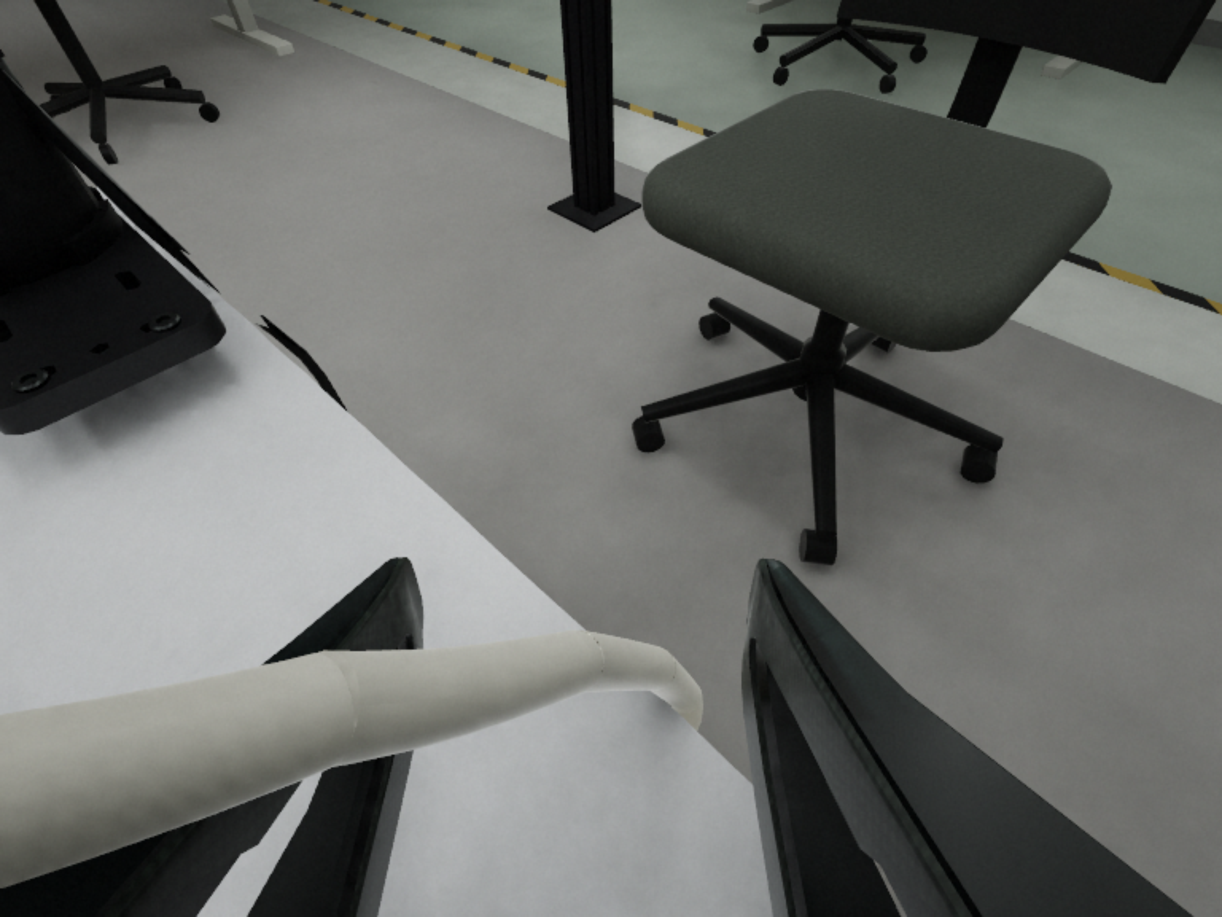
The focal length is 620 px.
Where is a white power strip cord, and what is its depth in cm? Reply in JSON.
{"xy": [132, 766], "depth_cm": 3.5}
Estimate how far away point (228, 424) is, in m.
0.213
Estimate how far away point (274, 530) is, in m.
0.184
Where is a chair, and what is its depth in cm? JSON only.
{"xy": [844, 163], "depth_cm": 79.2}
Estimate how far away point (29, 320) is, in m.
0.207
